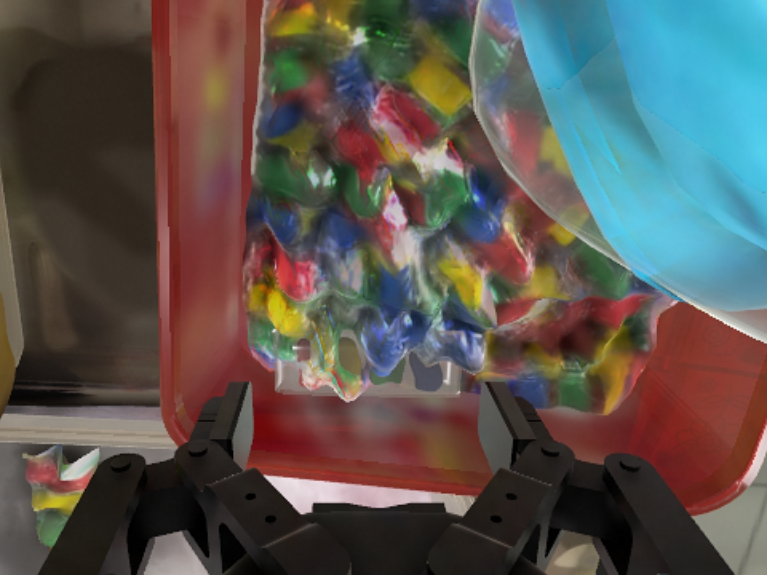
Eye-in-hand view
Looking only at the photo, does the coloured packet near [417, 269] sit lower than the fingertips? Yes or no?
No.
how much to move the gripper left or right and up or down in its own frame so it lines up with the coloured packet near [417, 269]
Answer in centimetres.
right: 2.0, up: 3.7
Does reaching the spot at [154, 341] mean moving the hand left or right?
left
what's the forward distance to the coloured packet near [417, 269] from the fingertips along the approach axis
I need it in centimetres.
3.4
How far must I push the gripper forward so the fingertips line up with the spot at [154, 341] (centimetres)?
6.2
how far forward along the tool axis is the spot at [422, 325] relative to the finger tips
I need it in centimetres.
3.6
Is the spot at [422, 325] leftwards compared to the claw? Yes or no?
No.
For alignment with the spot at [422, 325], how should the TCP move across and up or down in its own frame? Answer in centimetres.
right: 2.4, up: 1.4
